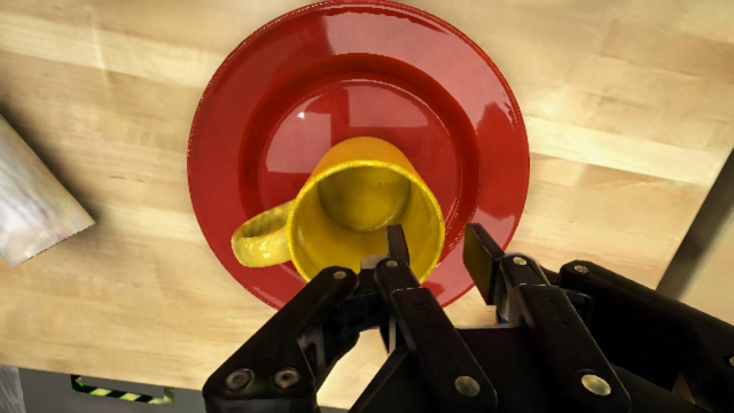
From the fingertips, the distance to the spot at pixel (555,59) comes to 190 mm.
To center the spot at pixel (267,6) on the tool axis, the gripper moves 101 mm left and 124 mm up.
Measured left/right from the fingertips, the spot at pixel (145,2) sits 187 mm left.
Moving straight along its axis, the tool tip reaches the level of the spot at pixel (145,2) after 123 mm.
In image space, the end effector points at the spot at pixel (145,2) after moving up.
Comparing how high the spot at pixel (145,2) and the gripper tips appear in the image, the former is higher.
